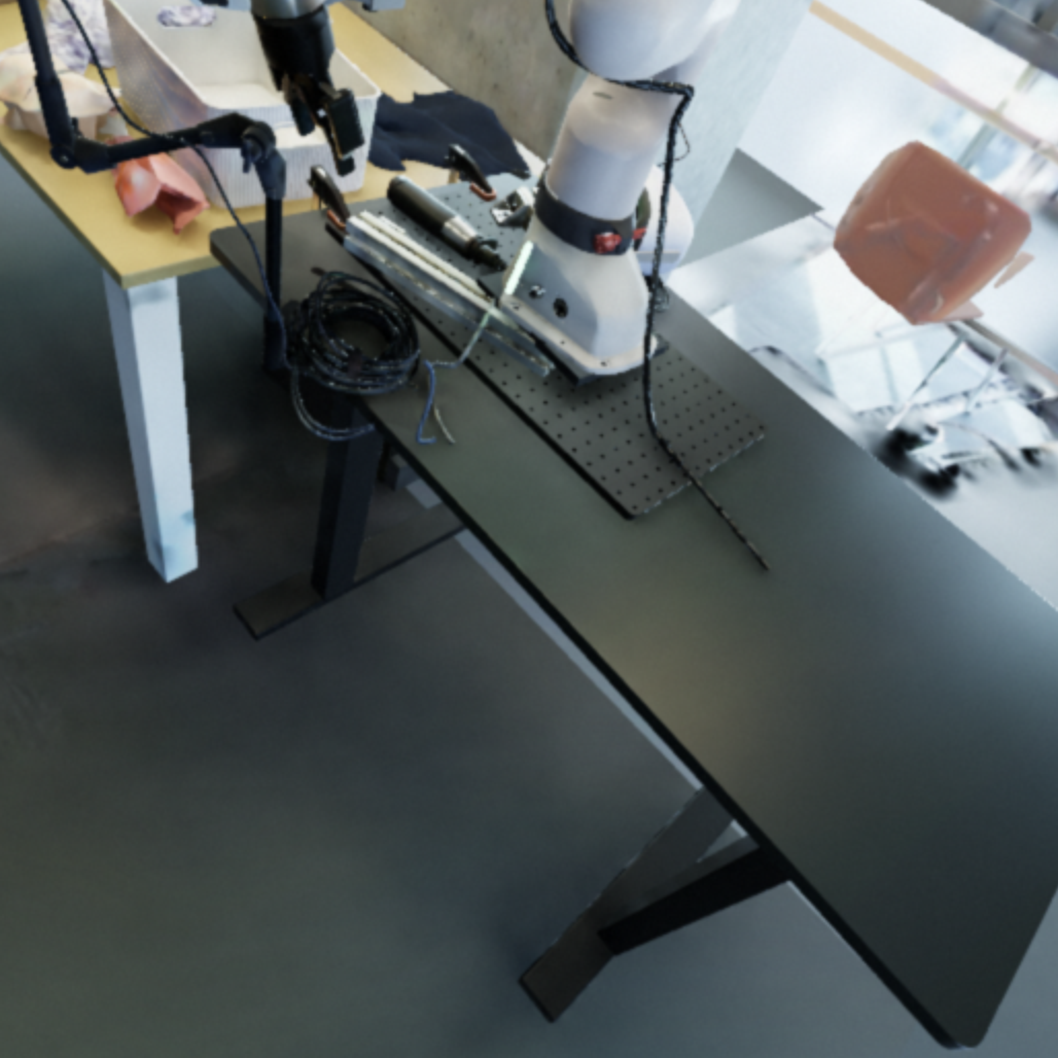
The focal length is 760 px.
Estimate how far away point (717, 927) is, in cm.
155.9
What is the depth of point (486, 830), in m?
1.549
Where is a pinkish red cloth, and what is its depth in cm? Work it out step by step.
Location: (155, 184)
Opposite edges: (133, 215), (181, 167)
Span in pixels = √((181 - 133)² + (215 - 167)²) = 68 px
Real span ≈ 10.0 cm
Distance = focal length × real span / span in pixels = 760 × 10.0 / 68 = 111.8 cm
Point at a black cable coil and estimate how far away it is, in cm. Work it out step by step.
Location: (377, 377)
Opposite edges: (298, 308), (417, 368)
Span in pixels = √((417 - 298)² + (368 - 308)²) = 133 px
Real span ≈ 15.3 cm
Distance = focal length × real span / span in pixels = 760 × 15.3 / 133 = 87.4 cm
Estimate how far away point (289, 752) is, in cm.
153.5
